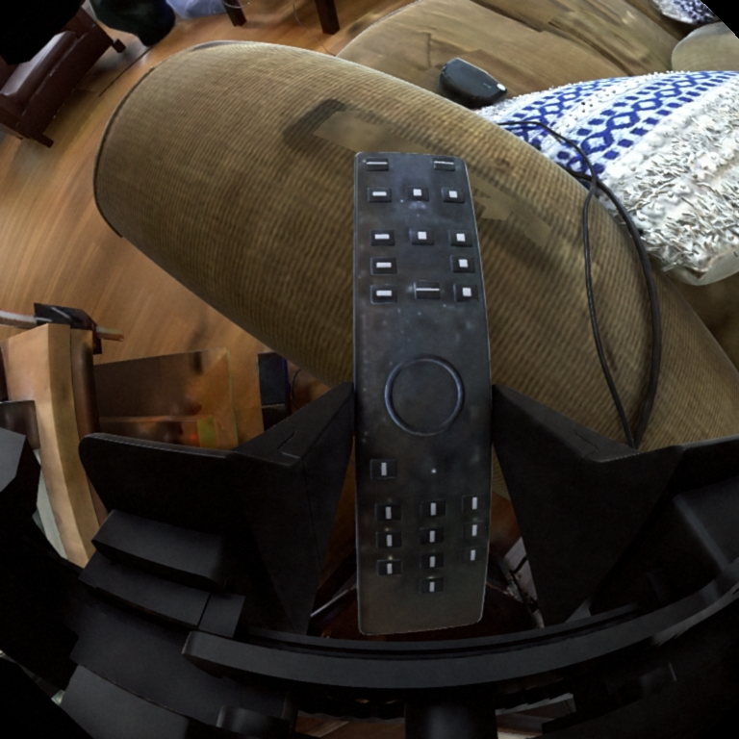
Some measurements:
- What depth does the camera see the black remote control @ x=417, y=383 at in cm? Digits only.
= 9.9
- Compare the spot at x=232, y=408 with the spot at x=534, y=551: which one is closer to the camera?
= spot at x=534, y=551
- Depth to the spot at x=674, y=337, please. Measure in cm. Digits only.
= 15.6
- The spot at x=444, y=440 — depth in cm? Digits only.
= 9.8
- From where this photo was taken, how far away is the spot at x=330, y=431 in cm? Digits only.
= 7.5
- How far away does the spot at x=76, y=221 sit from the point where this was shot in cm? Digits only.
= 98.4
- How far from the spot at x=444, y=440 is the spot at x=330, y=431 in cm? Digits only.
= 3.9
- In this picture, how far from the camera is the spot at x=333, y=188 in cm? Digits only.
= 16.7
